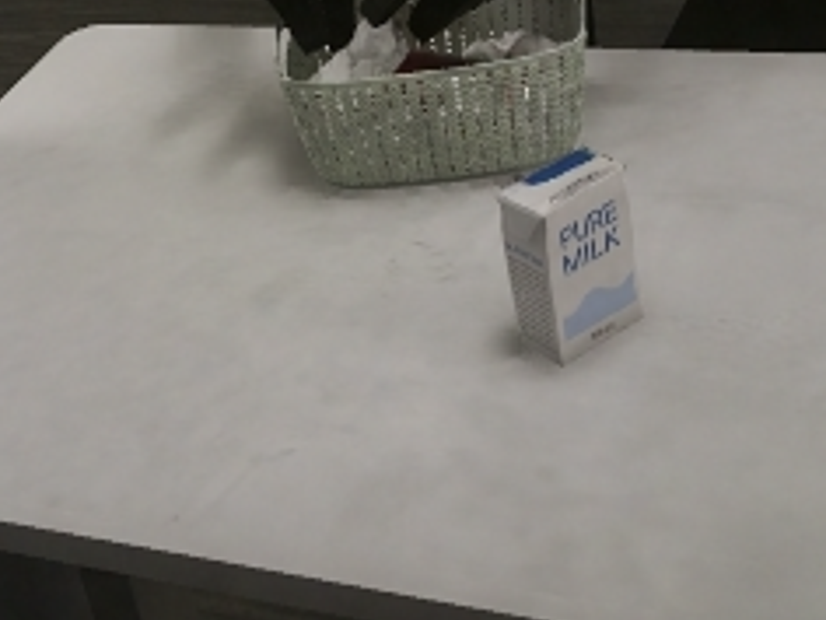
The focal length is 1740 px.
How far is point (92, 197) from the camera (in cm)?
129.3
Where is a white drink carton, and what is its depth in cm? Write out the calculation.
Position in the image: (579, 225)
Endpoints: (558, 161), (582, 353)
Span in pixels = sqrt((582 - 558)^2 + (353 - 161)^2) = 193 px
Real span: about 11.4 cm
Depth = focal length * real span / span in pixels = 1740 * 11.4 / 193 = 102.8 cm
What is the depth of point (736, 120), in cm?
119.4
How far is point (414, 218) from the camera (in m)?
1.18
